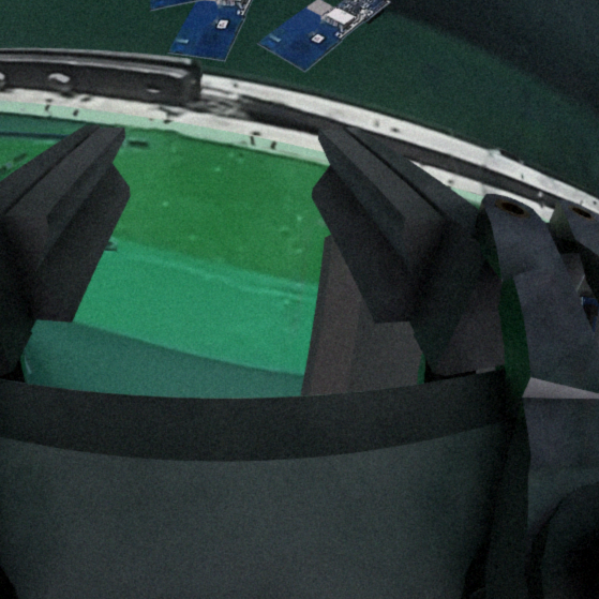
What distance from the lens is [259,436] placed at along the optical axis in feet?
0.080

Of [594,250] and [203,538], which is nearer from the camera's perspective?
[203,538]

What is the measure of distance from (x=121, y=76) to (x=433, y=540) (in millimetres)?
211

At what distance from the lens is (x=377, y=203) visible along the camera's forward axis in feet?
0.218

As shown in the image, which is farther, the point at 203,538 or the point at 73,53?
the point at 73,53

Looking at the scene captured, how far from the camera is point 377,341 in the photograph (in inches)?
7.86

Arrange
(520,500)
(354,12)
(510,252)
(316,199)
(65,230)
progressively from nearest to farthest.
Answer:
(520,500) → (510,252) → (65,230) → (316,199) → (354,12)

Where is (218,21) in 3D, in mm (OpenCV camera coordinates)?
(-40, -161, 177)

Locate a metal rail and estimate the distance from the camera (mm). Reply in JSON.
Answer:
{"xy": [495, 173], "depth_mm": 223}

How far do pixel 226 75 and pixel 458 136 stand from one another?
149mm

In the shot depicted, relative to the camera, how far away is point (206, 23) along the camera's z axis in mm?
177

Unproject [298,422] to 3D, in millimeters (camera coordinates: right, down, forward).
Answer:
(0, 9, 26)

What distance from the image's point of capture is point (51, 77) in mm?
152

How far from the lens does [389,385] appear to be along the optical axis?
0.202 m

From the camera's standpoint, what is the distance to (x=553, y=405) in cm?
2.4

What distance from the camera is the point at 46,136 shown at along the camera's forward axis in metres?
0.160

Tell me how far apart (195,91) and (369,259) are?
0.153 m

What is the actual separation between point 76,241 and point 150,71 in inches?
5.34
